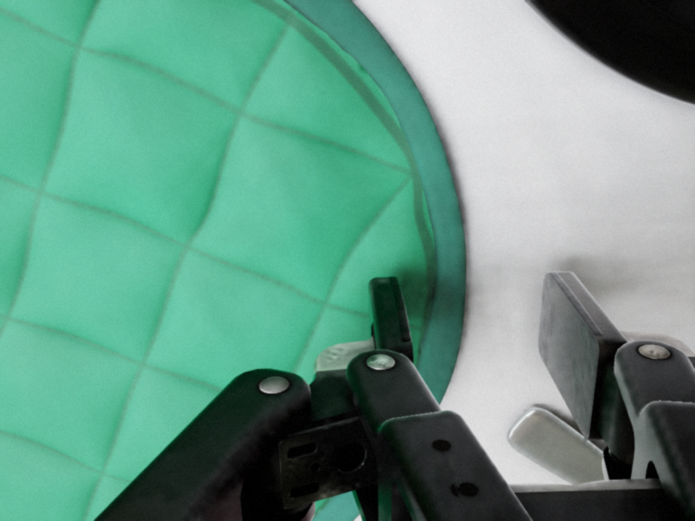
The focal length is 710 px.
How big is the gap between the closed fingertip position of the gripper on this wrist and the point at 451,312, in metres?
0.014

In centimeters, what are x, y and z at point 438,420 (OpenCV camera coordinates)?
(1.3, 2.2, 9.8)

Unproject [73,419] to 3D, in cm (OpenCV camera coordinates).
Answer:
(-7.1, 4.1, 18.6)

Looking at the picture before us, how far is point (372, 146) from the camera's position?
166 millimetres

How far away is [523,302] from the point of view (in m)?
0.188

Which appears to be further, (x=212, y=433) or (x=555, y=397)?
(x=555, y=397)

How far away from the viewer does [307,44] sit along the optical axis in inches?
6.12

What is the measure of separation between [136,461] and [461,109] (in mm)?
126

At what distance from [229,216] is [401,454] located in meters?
0.091

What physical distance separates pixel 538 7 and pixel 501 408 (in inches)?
4.18

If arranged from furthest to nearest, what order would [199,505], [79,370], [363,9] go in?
[79,370] → [363,9] → [199,505]

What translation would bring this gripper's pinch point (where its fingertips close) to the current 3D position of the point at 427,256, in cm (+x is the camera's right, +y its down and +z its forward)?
(-0.8, -1.3, 0.8)

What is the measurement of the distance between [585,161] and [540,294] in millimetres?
36

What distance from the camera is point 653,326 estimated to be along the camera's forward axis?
19.2 cm

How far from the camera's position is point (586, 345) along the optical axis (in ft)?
0.452

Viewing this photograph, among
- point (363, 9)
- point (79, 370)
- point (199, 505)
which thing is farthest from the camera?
point (79, 370)

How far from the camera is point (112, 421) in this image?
0.188m

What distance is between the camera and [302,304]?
17.8 cm

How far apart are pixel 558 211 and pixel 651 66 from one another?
0.039 metres

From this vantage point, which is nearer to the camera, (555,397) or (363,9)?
(363,9)

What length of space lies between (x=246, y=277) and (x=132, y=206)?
32mm

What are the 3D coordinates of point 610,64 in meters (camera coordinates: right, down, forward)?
(0.060, -0.045, 0.162)

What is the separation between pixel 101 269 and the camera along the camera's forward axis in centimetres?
17.1

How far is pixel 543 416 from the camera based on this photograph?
0.645ft

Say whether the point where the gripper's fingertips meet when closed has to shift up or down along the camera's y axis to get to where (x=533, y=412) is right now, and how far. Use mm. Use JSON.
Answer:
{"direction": "down", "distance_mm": 30}

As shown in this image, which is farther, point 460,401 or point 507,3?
point 460,401

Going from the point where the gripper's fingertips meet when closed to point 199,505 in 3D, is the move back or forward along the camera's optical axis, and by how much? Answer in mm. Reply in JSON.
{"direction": "back", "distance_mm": 78}
